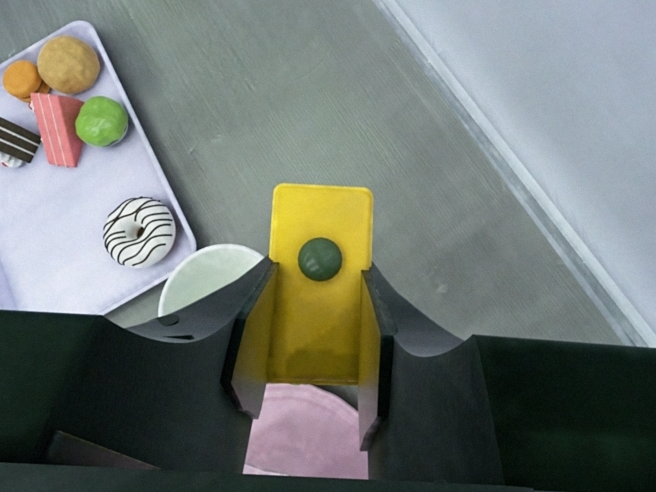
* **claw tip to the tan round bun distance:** 42 cm
